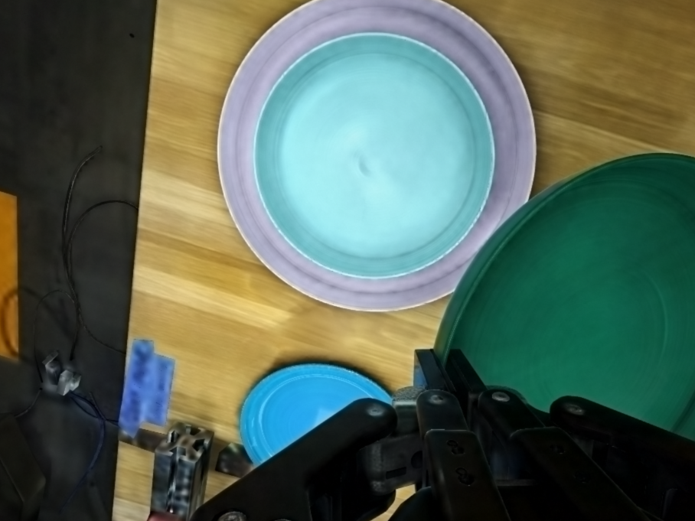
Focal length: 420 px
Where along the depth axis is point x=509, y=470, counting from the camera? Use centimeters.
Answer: Close to 10.1 cm.
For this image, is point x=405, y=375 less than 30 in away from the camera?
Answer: yes
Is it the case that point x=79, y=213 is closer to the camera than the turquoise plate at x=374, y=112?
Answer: no
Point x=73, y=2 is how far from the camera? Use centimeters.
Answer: Somewhere near 101.9 cm.
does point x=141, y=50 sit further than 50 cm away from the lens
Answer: yes
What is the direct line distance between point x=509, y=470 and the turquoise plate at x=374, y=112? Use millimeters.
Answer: roughly 279 mm
